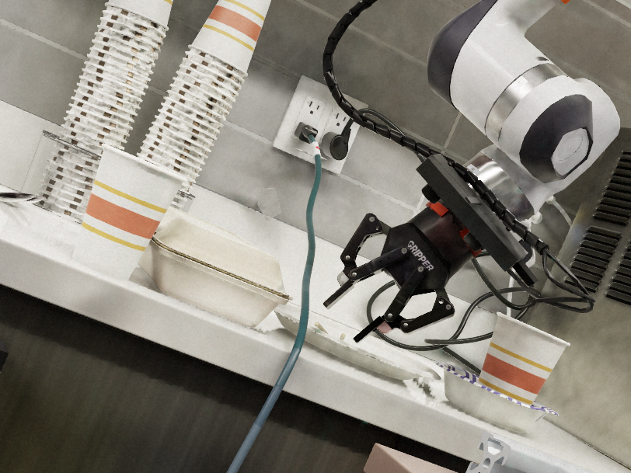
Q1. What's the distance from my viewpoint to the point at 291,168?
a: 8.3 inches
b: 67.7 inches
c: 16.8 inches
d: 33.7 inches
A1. b: 67.7 inches

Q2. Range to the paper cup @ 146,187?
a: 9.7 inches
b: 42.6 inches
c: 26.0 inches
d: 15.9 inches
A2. b: 42.6 inches

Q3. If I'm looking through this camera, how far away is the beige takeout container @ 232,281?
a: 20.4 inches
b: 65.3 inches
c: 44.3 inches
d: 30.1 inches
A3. c: 44.3 inches

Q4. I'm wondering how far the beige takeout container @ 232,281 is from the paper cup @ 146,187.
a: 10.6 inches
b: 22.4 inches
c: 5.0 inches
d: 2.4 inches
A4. c: 5.0 inches

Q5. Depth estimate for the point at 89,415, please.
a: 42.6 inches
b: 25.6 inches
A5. a: 42.6 inches

